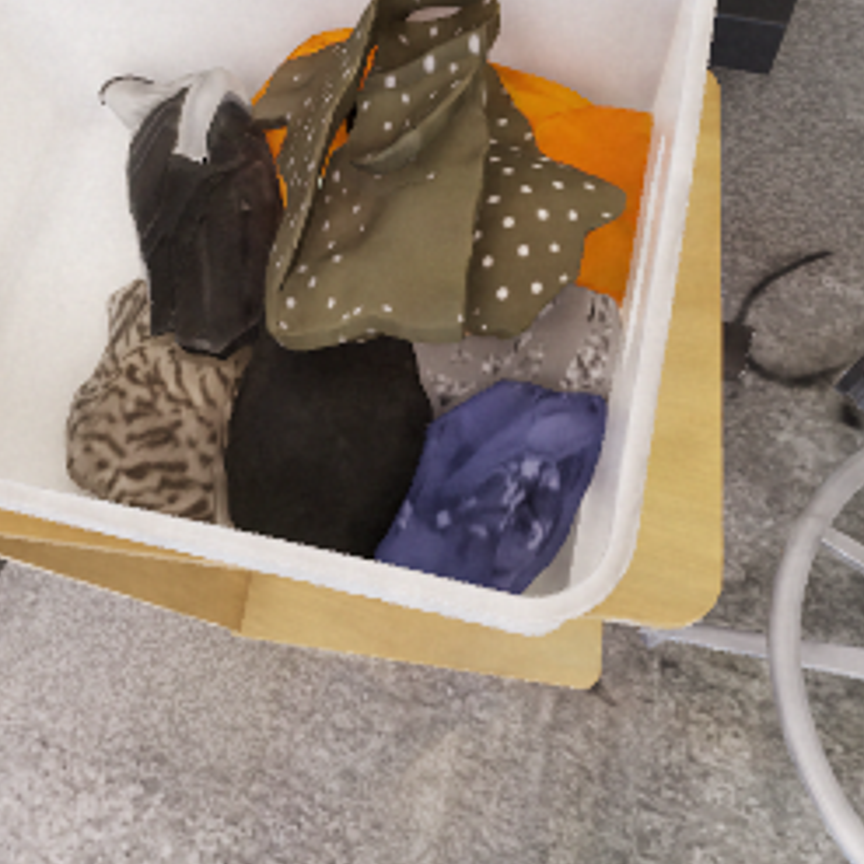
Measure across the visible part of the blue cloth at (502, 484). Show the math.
Real size ≈ 6.4 cm
Opposite edges: (423, 450), (573, 514)
Size in pixels = √((573 − 423)² + (514 − 450)²) = 163 px
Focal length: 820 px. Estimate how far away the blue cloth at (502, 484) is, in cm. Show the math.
Depth = focal length × real size ÷ size in pixels = 820 × 6.4 ÷ 163 = 32.2 cm
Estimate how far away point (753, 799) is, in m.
0.91
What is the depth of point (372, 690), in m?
1.02
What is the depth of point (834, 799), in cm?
67.9
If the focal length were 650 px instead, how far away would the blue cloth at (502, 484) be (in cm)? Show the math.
Depth = focal length × real size ÷ size in pixels = 650 × 6.4 ÷ 163 = 25.5 cm
